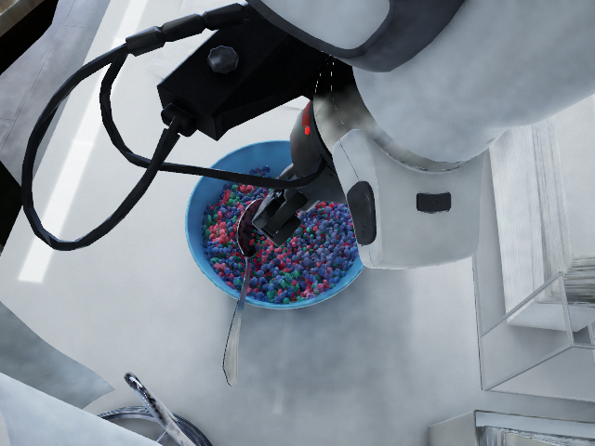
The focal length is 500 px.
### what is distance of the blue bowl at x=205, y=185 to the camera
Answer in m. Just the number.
0.484

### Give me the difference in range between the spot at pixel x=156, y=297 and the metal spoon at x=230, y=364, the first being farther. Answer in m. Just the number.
0.119

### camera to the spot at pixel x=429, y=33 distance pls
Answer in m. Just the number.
0.171

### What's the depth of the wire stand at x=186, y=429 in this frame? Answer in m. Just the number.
0.412

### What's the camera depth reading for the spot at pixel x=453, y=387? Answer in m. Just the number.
0.455

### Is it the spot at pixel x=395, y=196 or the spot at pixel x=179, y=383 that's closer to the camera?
spot at pixel x=395, y=196

